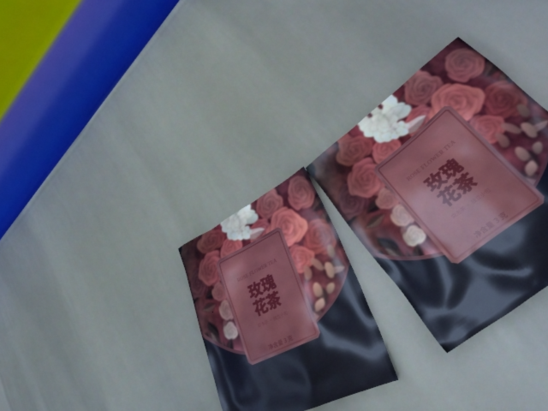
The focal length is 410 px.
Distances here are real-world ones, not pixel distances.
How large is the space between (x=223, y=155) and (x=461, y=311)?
12.9 centimetres

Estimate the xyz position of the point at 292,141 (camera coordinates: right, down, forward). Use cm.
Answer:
(0.9, -3.0, 19.0)

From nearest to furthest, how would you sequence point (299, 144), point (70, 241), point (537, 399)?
point (537, 399) → point (299, 144) → point (70, 241)

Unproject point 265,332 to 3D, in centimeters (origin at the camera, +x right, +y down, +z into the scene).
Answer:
(-0.3, 5.5, 17.7)

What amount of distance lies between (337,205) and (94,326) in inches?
6.28

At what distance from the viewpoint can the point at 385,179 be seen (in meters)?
0.161

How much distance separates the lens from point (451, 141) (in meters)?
0.150

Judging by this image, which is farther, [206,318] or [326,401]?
[206,318]

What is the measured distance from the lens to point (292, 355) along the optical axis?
169mm

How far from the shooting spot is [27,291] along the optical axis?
0.270 meters

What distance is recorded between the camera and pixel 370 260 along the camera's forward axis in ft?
0.539

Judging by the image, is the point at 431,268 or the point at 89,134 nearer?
the point at 431,268

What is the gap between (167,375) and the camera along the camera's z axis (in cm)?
20.6

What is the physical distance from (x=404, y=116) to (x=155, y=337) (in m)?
0.163

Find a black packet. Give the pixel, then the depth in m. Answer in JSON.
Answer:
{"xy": [279, 341], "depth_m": 0.173}

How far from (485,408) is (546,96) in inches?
4.39

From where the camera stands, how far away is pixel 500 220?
0.138 m

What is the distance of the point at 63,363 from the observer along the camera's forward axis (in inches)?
9.60
